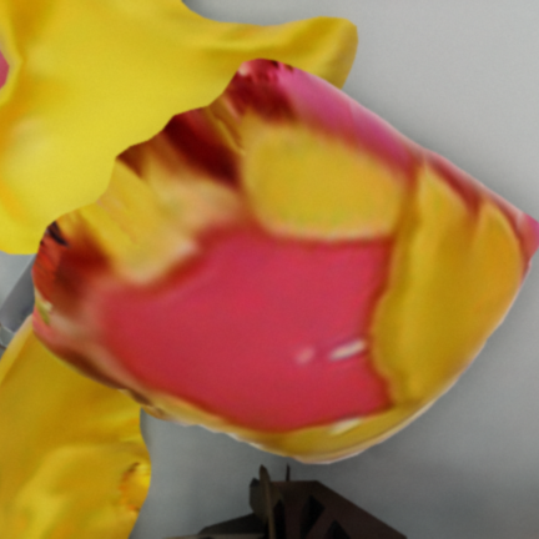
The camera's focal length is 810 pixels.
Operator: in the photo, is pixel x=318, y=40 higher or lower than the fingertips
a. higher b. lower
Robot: a. higher
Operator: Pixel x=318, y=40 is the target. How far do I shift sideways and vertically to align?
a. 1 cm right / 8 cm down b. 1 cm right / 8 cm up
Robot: b. 1 cm right / 8 cm up
